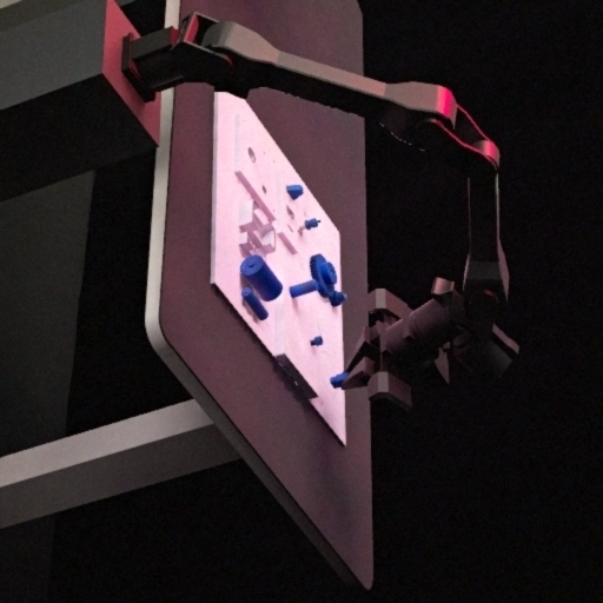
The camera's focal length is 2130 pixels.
**Tell me how far into the scene the thin blue cylinder @ (259, 313) sits, measured from the camera. Use metres.**
2.71 meters.

**What's the camera's distance to the large blue cylinder @ (254, 278), in metres?**
Its depth is about 2.70 meters.

**How much depth separates the blue disc @ (325, 287) from the surface at (336, 4), in metres?**
The surface at (336, 4) is farther by 0.52 meters.

**what depth is the surface at (253, 143) at
Use metres.**
Estimated at 2.87 meters.

**Find the distance between the surface at (311, 397) and the camera. Use metres.**
About 2.80 meters.

